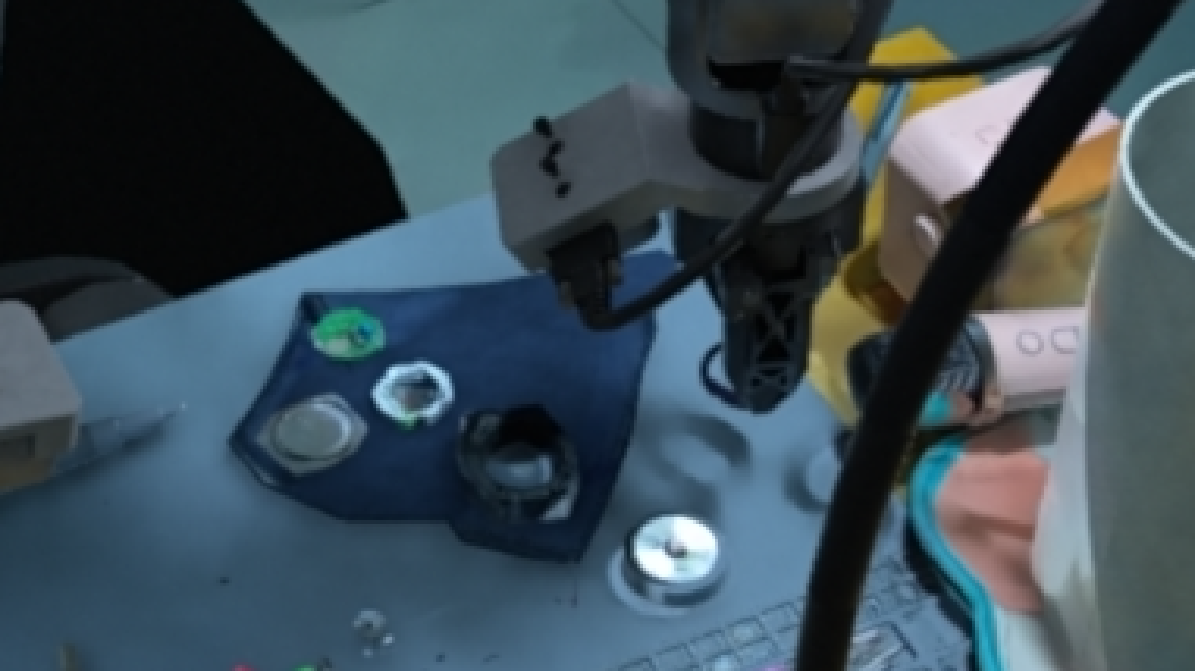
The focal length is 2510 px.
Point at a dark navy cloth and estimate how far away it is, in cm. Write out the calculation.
Position in the image: (531, 349)
Endpoints: (277, 357), (630, 443)
Span in pixels = sqrt((630 - 277)^2 + (443 - 357)^2) = 363 px
Real span: about 13.6 cm
Depth = focal length * real span / span in pixels = 2510 * 13.6 / 363 = 94.0 cm
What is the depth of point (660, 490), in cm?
88.5
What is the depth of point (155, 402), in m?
0.937
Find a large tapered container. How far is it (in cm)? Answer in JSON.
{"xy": [1180, 565], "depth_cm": 74.9}
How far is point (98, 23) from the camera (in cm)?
161.5
